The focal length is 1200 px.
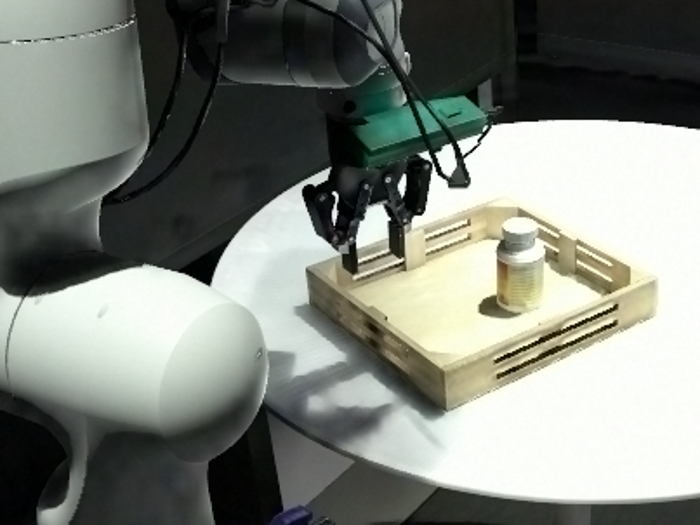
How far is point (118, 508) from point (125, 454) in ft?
0.194

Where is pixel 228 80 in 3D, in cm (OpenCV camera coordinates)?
(-10.7, -16.0, 107.6)

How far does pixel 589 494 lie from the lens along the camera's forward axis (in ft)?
3.608

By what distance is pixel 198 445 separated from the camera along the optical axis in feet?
2.190

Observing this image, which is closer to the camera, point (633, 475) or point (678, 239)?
point (633, 475)

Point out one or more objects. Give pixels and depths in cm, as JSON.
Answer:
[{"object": "bottle", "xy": [520, 287], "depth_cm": 136.4}]

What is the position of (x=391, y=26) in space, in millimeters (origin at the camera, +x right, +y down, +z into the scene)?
(37, -207, 1070)

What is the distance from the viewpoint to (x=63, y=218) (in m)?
0.717

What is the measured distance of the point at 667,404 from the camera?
1211 mm

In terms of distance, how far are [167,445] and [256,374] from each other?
63 mm

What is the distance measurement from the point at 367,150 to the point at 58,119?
1.564 feet

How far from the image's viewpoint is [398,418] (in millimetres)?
1229

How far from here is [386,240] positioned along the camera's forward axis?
4.794 ft

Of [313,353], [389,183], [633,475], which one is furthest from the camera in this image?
[313,353]

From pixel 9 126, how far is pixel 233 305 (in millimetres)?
153

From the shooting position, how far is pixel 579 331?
1294mm

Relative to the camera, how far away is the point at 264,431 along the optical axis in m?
2.255

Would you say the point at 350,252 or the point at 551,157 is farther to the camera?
the point at 551,157
